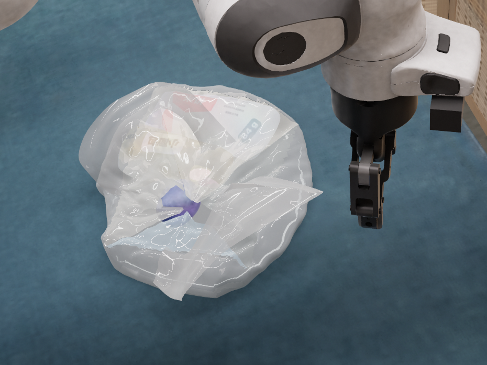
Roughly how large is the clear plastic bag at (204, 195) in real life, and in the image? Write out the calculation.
True span: about 26.9 cm
Opposite edges: (165, 82), (237, 289)
Span in pixels = sqrt((237 - 165)^2 + (289 - 82)^2) = 219 px
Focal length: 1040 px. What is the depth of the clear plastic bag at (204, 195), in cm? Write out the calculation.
Depth = focal length * true span / span in pixels = 1040 * 26.9 / 219 = 127.7 cm
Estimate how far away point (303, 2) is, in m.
0.751
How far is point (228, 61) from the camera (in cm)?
78.3
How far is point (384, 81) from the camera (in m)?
0.835
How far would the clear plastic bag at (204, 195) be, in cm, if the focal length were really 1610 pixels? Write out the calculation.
Depth = focal length * true span / span in pixels = 1610 * 26.9 / 219 = 197.8 cm
